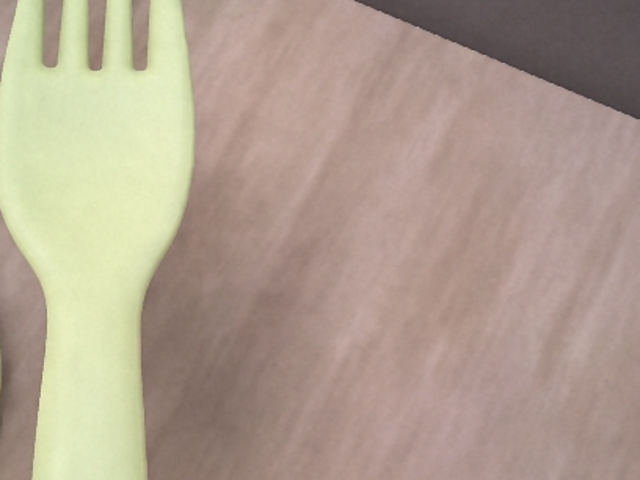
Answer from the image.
The pale yellow fork at (82,168) to the spot at pixel (548,107), how far, in millimeters?
Answer:
roughly 100 mm
Could you estimate how far the pale yellow fork at (82,168) is from the camera, in millimeters?
Answer:
roughly 192 mm
What's the straight distance from the spot at pixel (215,141) over to the spot at pixel (2,149), in millimeters?
Answer:
roughly 65 mm
Which of the spot at pixel (2,149) or the spot at pixel (548,107) is the shorter distance from the camera?
Answer:
the spot at pixel (2,149)
How far back from the lens is the spot at pixel (30,165), in millimeters?
Answer:
roughly 190 mm
Calculate the distance from the spot at pixel (30,165) to the spot at pixel (63,298). (in millimeters)
Answer:
roughly 21 mm
Can you tell how far the spot at pixel (10,262) is from the camera, in millimeters?
Answer:
roughly 237 mm
